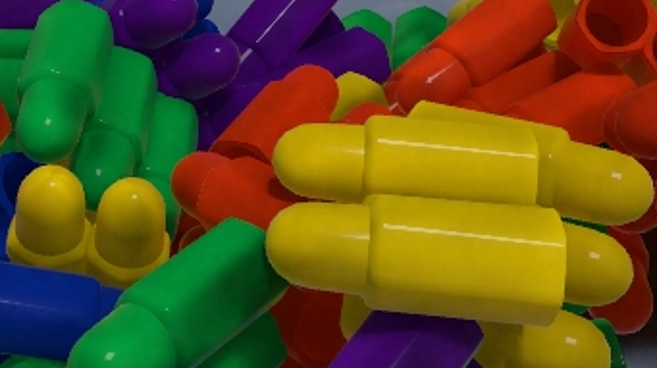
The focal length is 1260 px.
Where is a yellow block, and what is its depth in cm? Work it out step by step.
Position in the image: (459, 257)
Edge pixels: (287, 206), (564, 228)
Size in the image = sqrt((564 - 287)^2 + (228 - 206)^2) = 278 px
True size ≈ 3.6 cm
Distance = focal length * true size / size in the image = 1260 * 3.6 / 278 = 16.3 cm
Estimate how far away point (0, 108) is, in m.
0.25
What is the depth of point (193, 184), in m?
0.21
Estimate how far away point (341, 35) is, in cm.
28.4
